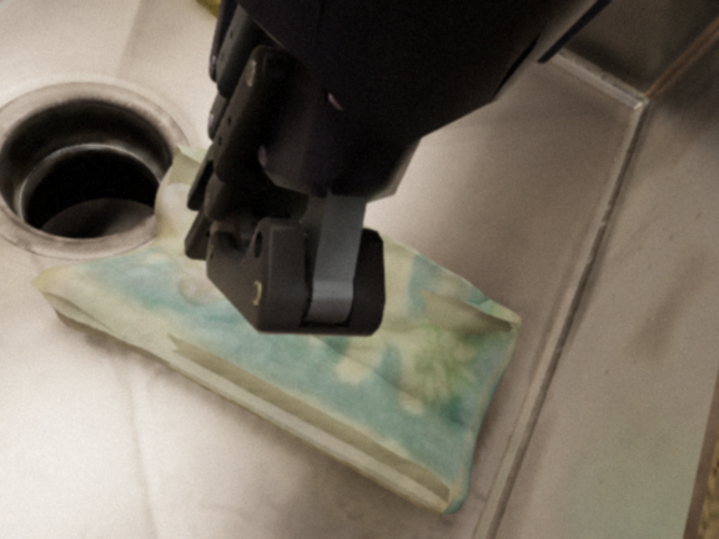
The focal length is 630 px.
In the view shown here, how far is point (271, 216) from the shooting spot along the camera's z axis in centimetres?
18.0

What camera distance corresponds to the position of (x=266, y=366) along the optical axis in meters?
0.28

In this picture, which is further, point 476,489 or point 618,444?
point 476,489

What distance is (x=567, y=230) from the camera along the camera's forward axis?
39.1 centimetres

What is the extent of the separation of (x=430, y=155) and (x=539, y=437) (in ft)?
0.60

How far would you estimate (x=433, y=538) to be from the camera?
0.29 meters

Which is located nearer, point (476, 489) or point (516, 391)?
point (476, 489)

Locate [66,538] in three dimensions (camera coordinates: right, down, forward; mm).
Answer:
(-121, 111, 261)

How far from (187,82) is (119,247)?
0.12m

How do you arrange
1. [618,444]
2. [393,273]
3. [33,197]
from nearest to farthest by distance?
[618,444], [393,273], [33,197]

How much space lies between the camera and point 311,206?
0.437 feet

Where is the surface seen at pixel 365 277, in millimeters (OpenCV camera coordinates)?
(1, 2, 135)

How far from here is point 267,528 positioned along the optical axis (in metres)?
0.28

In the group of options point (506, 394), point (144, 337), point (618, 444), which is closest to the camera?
point (618, 444)

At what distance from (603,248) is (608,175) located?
2.96 inches

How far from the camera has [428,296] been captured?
0.961 ft

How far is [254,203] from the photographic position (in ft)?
0.57

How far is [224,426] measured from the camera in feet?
0.97

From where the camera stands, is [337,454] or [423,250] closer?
[337,454]

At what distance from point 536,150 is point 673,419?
0.24 meters

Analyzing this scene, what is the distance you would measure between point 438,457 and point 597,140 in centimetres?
26.7

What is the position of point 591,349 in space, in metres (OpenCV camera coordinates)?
(0.111, 0.039, 0.305)

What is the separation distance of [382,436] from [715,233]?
157 millimetres
